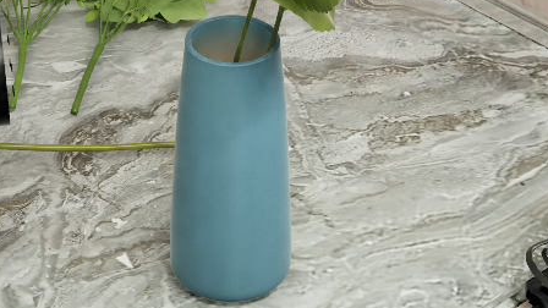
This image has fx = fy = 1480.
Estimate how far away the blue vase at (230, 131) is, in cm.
114.7
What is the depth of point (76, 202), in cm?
125.5
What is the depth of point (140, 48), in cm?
145.3
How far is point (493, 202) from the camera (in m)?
1.256
